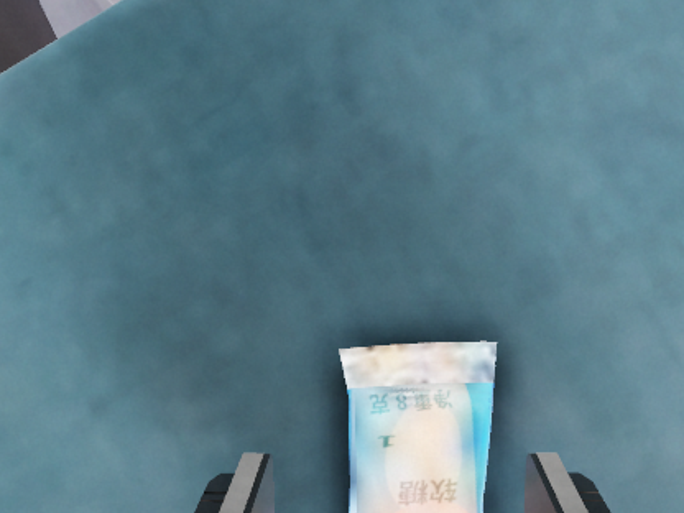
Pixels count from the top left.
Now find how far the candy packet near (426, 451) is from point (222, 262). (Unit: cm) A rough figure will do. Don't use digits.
Eight centimetres
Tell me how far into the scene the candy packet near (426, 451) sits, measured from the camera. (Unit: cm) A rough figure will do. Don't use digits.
Twenty-three centimetres
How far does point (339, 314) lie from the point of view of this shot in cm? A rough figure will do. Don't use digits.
Twenty-five centimetres
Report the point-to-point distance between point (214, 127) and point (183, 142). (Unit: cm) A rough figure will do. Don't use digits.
One centimetre
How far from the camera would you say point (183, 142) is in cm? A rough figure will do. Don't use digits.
Twenty-five centimetres
